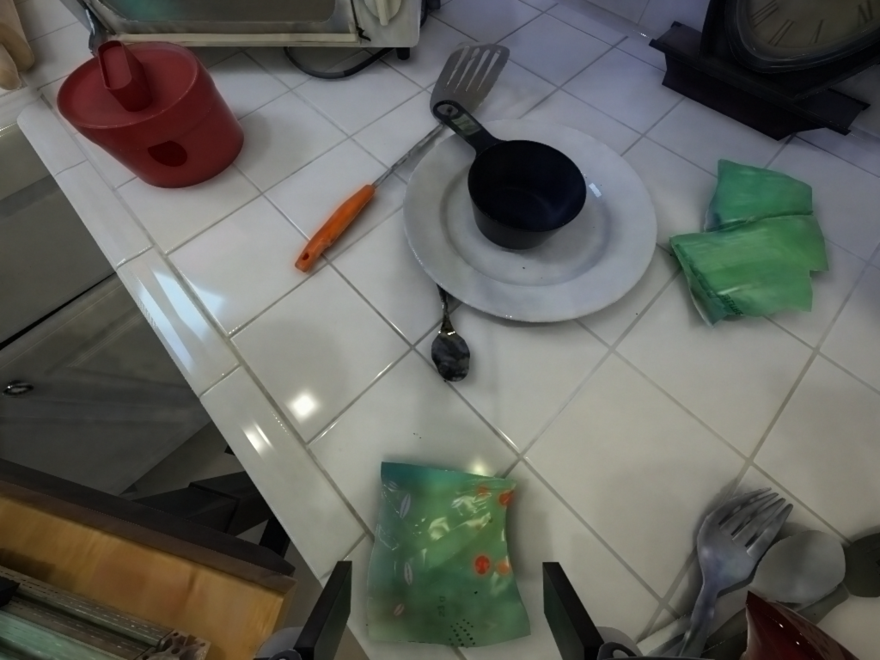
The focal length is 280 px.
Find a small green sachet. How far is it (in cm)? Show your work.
Pixel: (458, 588)
Edge pixels: (373, 550), (510, 563)
Size in pixels = √((510 − 373)² + (563 − 550)²) = 138 px
True size ≈ 7.9 cm
Distance = focal length × true size ÷ size in pixels = 280 × 7.9 ÷ 138 = 16.0 cm
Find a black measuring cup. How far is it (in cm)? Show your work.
Pixel: (519, 204)
Edge pixels: (476, 223), (516, 140)
Size in pixels = √((516 − 476)² + (223 − 140)²) = 92 px
True size ≈ 7.6 cm
Distance = focal length × true size ÷ size in pixels = 280 × 7.6 ÷ 92 = 23.1 cm
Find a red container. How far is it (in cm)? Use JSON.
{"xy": [125, 87], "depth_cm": 22.1}
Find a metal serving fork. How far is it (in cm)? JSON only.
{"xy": [722, 559], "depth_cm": 17.1}
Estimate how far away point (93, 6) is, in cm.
29.0
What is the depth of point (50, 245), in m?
0.41
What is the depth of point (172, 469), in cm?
102.8
